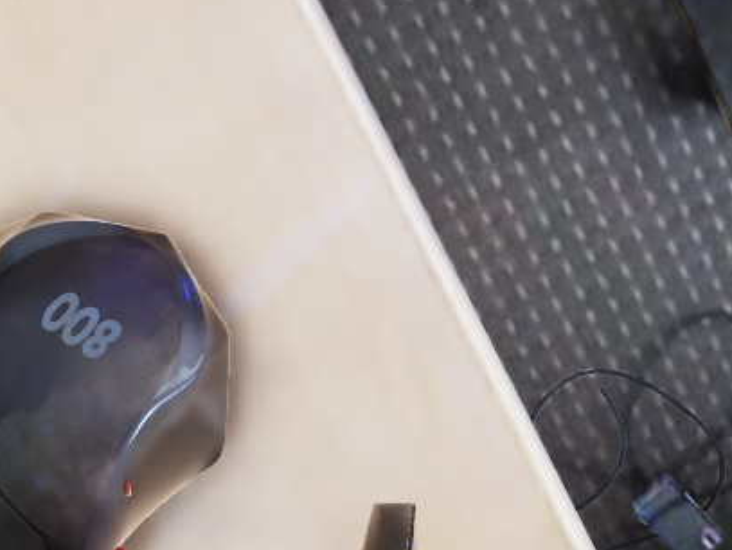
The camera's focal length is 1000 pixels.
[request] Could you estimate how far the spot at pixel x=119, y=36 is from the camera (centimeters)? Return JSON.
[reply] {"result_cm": 21.6}
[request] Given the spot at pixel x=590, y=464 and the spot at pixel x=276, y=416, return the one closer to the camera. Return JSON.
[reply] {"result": "spot at pixel x=276, y=416"}
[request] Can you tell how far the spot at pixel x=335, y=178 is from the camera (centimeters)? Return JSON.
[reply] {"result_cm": 21.6}
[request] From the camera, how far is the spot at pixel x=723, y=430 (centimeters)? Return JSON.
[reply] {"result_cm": 98.4}
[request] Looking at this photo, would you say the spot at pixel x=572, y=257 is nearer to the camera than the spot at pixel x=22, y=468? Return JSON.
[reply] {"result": false}
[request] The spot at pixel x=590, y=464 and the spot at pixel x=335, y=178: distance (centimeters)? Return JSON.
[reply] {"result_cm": 85.0}
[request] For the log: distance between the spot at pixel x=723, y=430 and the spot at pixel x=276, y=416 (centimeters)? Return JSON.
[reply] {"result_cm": 86.0}
